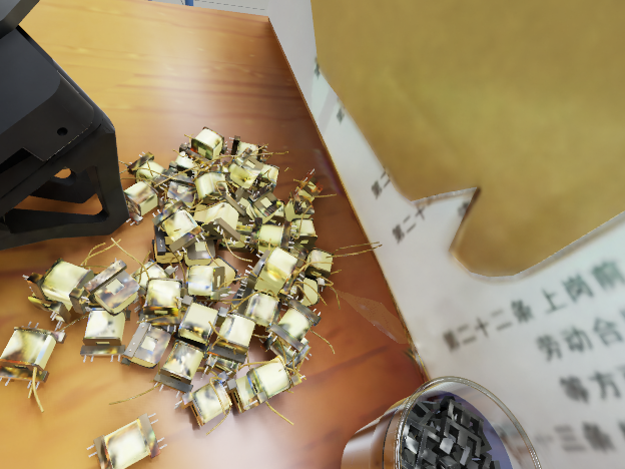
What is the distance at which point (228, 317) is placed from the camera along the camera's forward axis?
159mm

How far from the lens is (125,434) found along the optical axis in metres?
0.136

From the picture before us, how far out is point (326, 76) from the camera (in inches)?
10.22

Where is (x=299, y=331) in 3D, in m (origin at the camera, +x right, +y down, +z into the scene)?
(-0.006, 0.044, 0.165)

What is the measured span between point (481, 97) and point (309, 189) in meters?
0.114

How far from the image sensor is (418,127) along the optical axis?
18.6cm

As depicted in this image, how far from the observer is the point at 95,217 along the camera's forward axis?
0.171 meters

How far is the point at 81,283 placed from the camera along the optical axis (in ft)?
0.478

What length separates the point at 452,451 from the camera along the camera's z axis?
0.137m

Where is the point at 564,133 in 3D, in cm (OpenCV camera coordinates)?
(8.8, -3.5, 12.6)

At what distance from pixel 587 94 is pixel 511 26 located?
4.2cm

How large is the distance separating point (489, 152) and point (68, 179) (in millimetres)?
200

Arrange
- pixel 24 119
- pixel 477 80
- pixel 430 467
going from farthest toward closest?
pixel 477 80, pixel 430 467, pixel 24 119

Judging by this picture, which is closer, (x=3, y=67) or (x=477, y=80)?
(x=3, y=67)

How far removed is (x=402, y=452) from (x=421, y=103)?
0.509 feet

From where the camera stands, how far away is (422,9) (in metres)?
0.176

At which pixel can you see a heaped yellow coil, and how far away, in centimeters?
(261, 198), 19.8 centimeters

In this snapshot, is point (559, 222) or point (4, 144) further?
point (559, 222)
